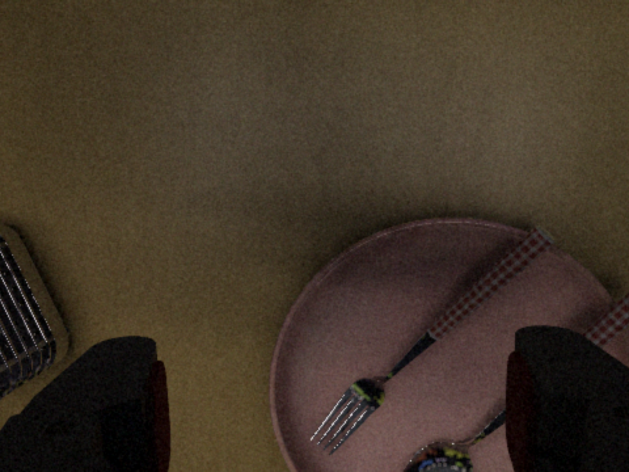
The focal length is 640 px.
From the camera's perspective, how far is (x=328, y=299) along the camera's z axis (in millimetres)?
390

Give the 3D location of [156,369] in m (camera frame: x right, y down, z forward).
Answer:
(-0.043, 0.036, 0.173)

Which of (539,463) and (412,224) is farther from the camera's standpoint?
(412,224)

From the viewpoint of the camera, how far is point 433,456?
398 millimetres

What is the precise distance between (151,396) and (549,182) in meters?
0.282

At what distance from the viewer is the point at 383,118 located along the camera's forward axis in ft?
1.230

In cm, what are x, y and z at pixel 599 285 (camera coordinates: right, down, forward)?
(15.1, 2.6, 33.8)

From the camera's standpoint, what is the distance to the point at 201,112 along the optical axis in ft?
1.274

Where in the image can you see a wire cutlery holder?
(55, 337)

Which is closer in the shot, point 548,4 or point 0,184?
point 548,4

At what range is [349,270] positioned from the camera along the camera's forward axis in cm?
38.4

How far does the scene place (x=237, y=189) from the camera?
393 millimetres

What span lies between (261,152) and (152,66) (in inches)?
3.32

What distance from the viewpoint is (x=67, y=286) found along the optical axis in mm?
419

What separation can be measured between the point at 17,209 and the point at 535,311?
33.1 cm

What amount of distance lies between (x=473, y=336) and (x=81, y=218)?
257 millimetres

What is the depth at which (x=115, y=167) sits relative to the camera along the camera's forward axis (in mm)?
401

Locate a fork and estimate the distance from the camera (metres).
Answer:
(523,260), 0.334 metres
